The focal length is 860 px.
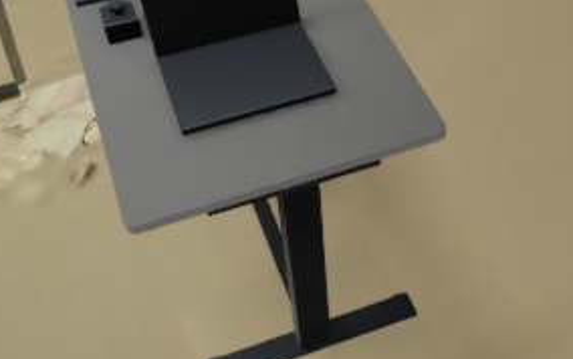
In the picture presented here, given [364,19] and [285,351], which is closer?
[364,19]

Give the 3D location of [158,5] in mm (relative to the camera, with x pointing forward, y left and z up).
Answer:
(1894, 276, 379)

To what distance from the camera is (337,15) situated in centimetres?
203.7

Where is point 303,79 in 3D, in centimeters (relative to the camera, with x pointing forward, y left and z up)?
(187.3, -3.7, 21.8)

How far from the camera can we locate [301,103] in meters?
1.850

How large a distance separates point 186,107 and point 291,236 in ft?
1.155

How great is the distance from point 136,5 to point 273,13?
1.192ft

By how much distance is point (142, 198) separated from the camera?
5.625 ft

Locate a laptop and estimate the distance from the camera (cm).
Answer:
(253, 21), 197.2 cm

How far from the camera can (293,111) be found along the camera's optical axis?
183.6 cm

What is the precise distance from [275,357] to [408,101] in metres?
0.784

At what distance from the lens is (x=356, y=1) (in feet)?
6.784

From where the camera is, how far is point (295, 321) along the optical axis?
216.1 centimetres

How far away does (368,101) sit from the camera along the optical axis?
1.838 m

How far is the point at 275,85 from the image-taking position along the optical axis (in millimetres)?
1868

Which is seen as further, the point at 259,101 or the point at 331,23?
the point at 331,23

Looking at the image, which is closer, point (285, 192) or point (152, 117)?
point (285, 192)

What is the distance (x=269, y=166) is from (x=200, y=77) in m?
0.297
